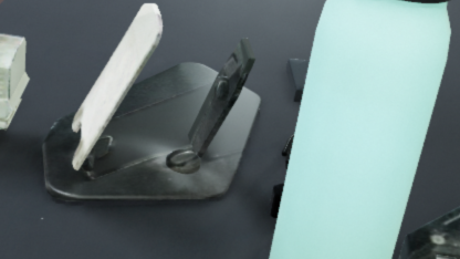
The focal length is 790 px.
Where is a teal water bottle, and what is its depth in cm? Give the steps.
Pixel: (358, 196)
Opposite edges: (297, 120), (422, 146)
Apparent size = √((422 - 297)² + (146 - 120)²) = 128 px
Actual size ≈ 5.8 cm
Distance from the camera = focal length · actual size / apparent size = 790 · 5.8 / 128 = 35.8 cm
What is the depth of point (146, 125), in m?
0.59
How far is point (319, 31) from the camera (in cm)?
34.8
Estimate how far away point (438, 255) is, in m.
0.48
